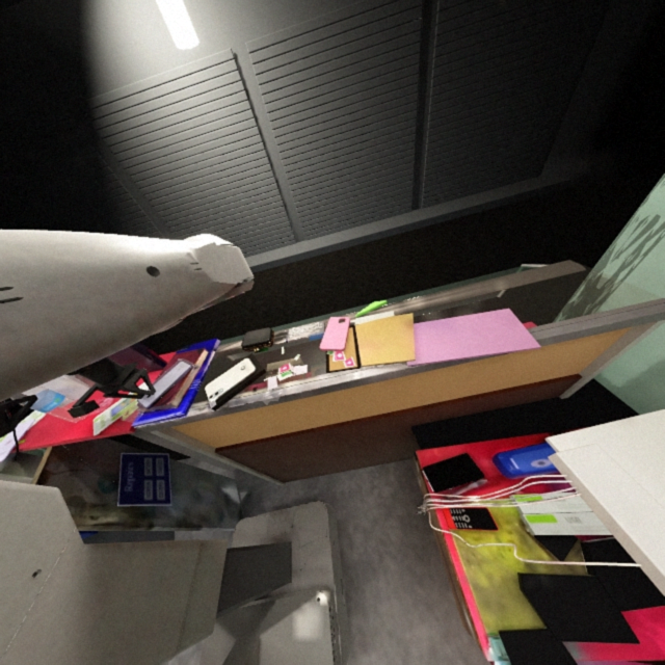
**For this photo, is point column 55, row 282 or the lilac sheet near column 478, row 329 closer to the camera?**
Point column 55, row 282.

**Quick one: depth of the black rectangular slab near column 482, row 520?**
~58.0 centimetres.

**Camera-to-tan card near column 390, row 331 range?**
~60.3 centimetres.

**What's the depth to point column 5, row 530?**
~23.8 centimetres.

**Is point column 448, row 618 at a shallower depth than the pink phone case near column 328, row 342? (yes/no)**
No.

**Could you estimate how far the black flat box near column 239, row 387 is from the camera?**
~57.0 centimetres.

